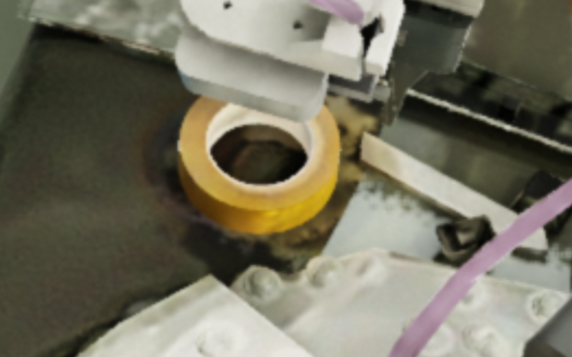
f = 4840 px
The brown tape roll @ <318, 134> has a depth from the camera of 5.0 feet.
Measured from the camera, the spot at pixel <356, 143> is 5.1 feet away.
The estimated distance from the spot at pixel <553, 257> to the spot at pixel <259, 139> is 0.3 feet.
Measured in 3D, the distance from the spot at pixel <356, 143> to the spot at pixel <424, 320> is 0.9 feet.
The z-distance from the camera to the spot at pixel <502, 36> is 5.2 feet.
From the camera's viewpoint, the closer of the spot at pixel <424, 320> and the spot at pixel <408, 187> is the spot at pixel <424, 320>.
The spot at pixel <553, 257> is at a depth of 5.0 feet.
